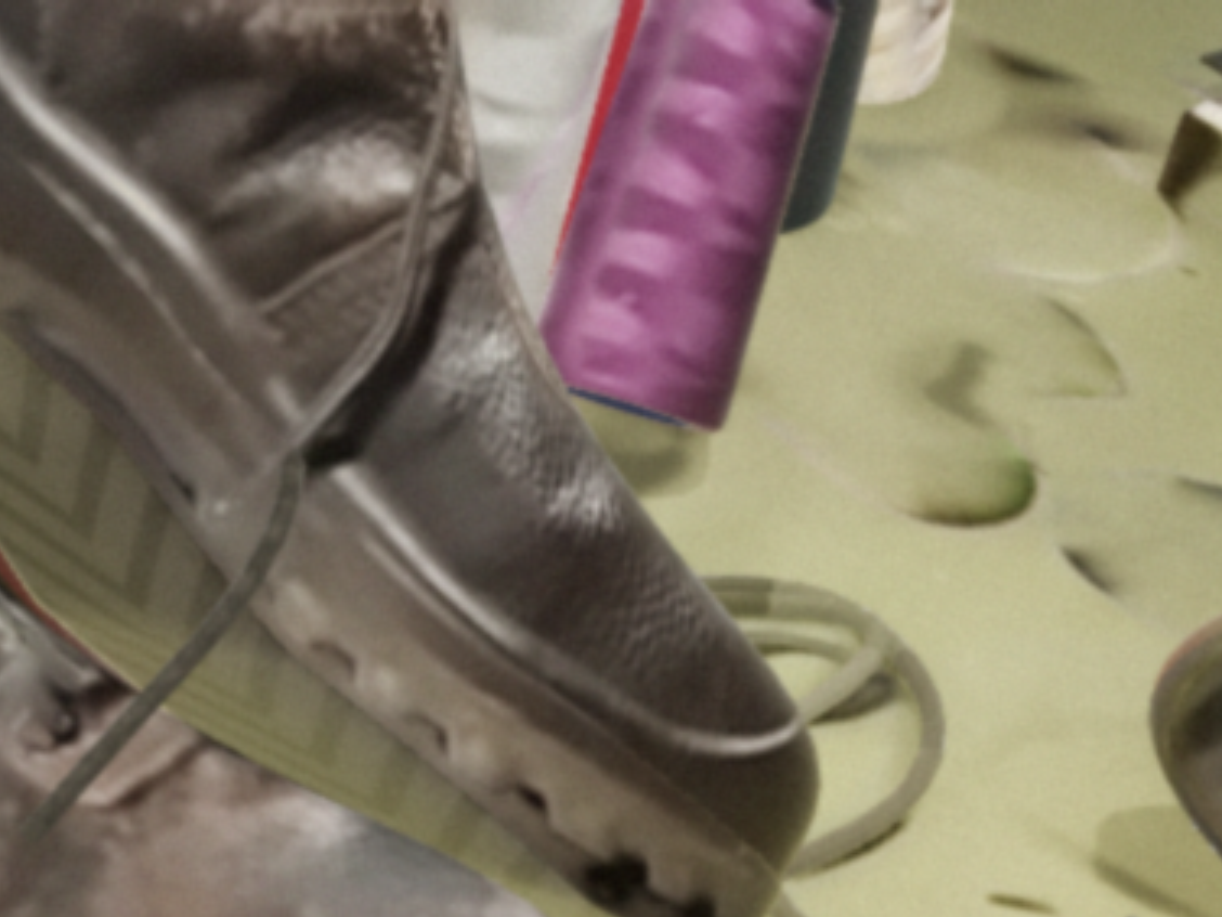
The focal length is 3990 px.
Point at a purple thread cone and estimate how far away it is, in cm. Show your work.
Position in the image: (693, 141)
Endpoints: (588, 168), (782, 222)
Apparent size = √((782 − 588)² + (222 − 168)²) = 201 px
Actual size ≈ 4.4 cm
Distance = focal length × actual size / apparent size = 3990 × 4.4 / 201 = 87.3 cm
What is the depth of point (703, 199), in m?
0.866
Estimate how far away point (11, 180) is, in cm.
61.4
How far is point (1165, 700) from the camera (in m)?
0.775
